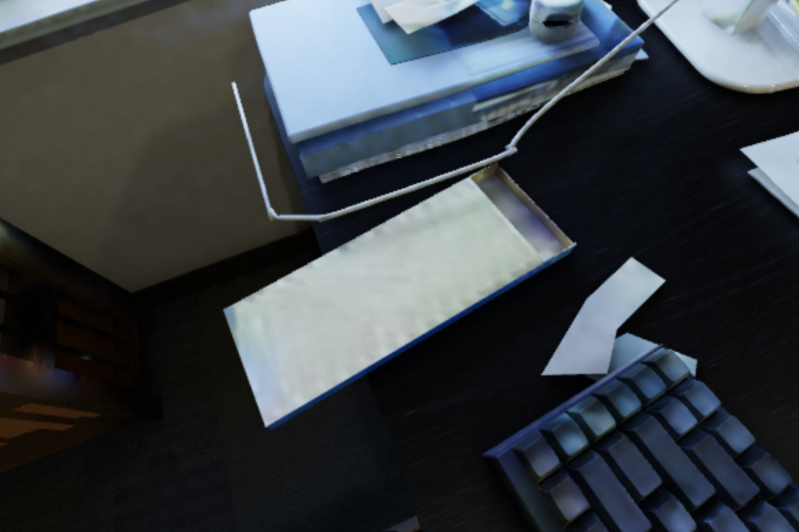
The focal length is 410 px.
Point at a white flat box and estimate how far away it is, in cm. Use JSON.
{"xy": [288, 366], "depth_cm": 27.1}
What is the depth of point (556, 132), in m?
0.35
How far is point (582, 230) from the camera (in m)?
0.31
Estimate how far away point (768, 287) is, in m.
0.27
